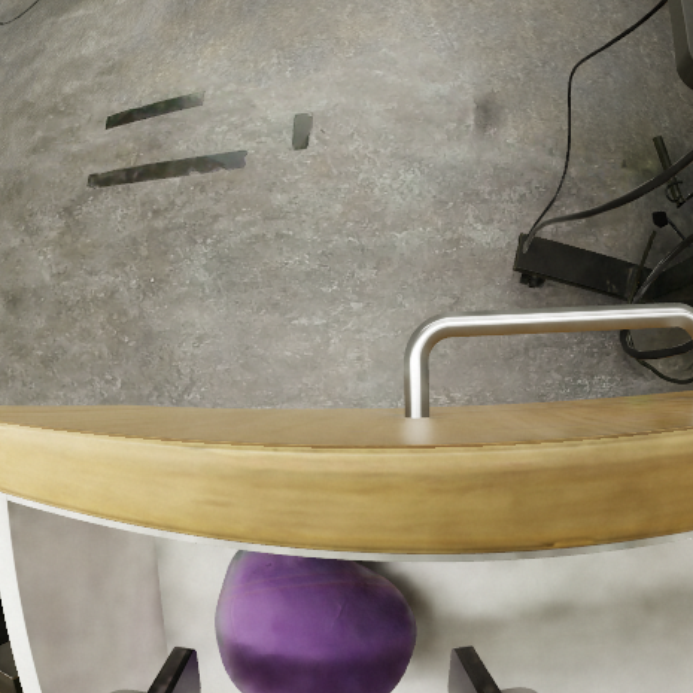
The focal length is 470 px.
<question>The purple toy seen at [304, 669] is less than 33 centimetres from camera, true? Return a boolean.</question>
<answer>True</answer>
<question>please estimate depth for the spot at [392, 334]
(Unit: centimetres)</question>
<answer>91.4 centimetres</answer>
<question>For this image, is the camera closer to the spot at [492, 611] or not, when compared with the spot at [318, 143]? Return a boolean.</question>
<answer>True</answer>
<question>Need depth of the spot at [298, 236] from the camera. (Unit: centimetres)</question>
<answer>97.3 centimetres</answer>
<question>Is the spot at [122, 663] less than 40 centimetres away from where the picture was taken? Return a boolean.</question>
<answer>True</answer>
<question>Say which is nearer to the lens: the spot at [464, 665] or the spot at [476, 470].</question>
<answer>The spot at [476, 470]</answer>
